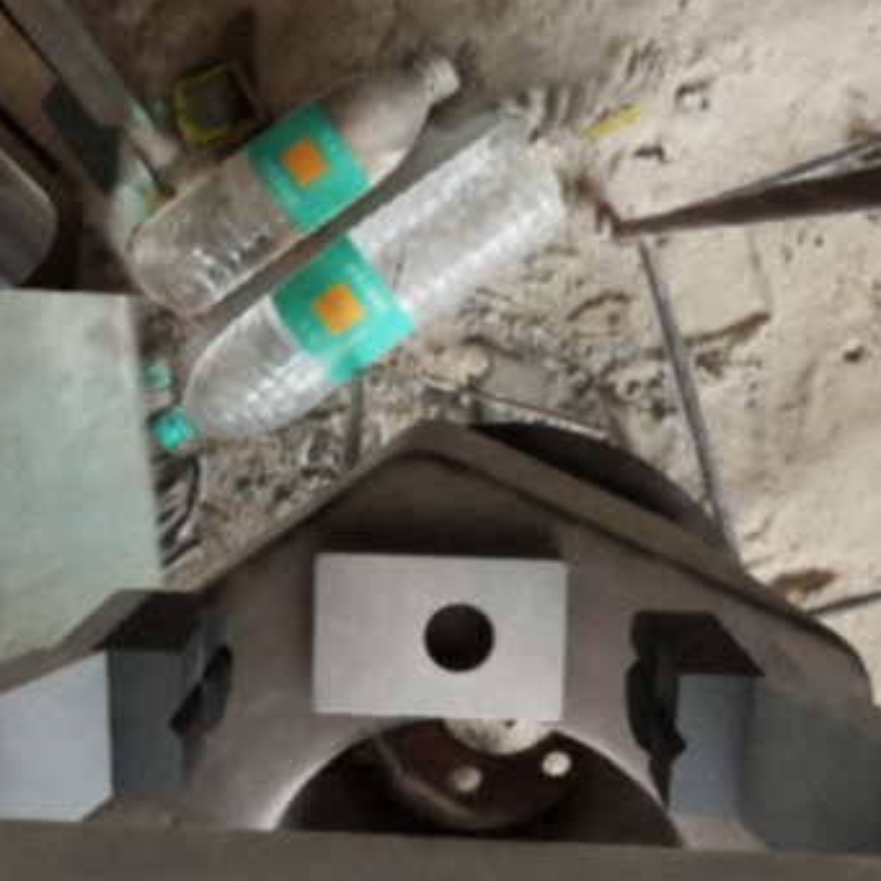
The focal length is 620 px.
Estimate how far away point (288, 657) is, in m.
0.099
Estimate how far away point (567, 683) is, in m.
0.098
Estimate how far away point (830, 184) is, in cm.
19.6
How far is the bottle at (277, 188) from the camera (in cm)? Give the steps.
Physical span ≈ 22.6 cm
Edge pixels: (144, 286), (433, 76)
Span in the image = sqrt((433 - 144)^2 + (286 - 76)^2) = 357 px
Distance = focal length * physical span / span in the image = 620 * 22.6 / 357 = 39.2 cm
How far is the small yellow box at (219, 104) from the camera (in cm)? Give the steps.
Physical span ≈ 5.4 cm
Edge pixels: (178, 125), (248, 90)
Span in the image = sqrt((248 - 178)^2 + (125 - 90)^2) = 78 px
Distance = focal length * physical span / span in the image = 620 * 5.4 / 78 = 42.9 cm
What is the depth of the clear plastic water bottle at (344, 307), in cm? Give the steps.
Physical span ≈ 30.7 cm
Edge pixels: (181, 432), (557, 146)
Span in the image = sqrt((557 - 181)^2 + (432 - 146)^2) = 472 px
Distance = focal length * physical span / span in the image = 620 * 30.7 / 472 = 40.3 cm
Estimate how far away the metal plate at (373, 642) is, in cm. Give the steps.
Physical span ≈ 3.8 cm
Edge pixels: (312, 626), (565, 635)
Span in the image = sqrt((565 - 312)^2 + (635 - 626)^2) = 253 px
Distance = focal length * physical span / span in the image = 620 * 3.8 / 253 = 9.3 cm
